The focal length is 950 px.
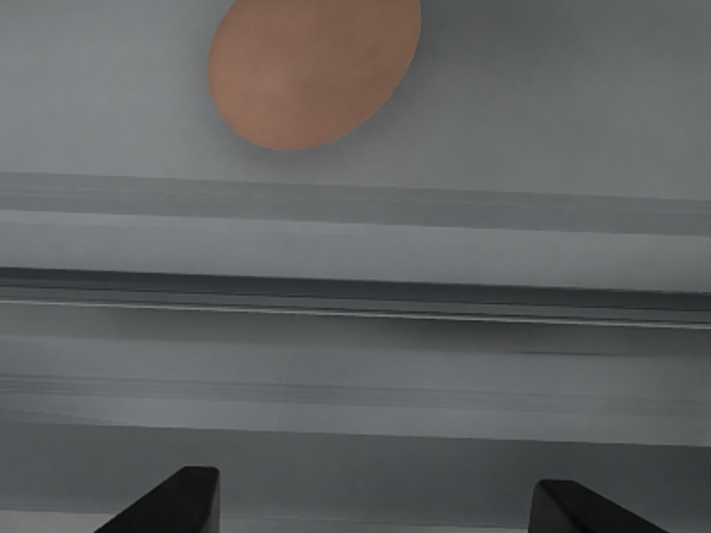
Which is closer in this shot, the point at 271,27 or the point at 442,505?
the point at 271,27

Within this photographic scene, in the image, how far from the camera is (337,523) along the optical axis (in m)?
0.28

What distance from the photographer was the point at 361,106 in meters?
0.23

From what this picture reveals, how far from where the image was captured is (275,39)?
0.21 m

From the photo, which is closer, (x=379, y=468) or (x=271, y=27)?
(x=271, y=27)

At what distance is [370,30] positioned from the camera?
0.720ft

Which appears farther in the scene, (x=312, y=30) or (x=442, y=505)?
(x=442, y=505)

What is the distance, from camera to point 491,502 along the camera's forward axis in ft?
0.91

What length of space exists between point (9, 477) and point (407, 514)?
114 mm

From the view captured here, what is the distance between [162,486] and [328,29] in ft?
0.47

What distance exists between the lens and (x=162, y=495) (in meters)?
0.09

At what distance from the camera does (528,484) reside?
10.98 inches

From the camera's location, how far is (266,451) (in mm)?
275

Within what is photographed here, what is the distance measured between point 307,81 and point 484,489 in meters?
0.13

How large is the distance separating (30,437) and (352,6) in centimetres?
15.3

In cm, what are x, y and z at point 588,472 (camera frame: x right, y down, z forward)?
(6.8, 6.0, 28.2)

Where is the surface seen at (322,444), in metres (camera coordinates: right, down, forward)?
(-0.010, 0.052, 0.277)
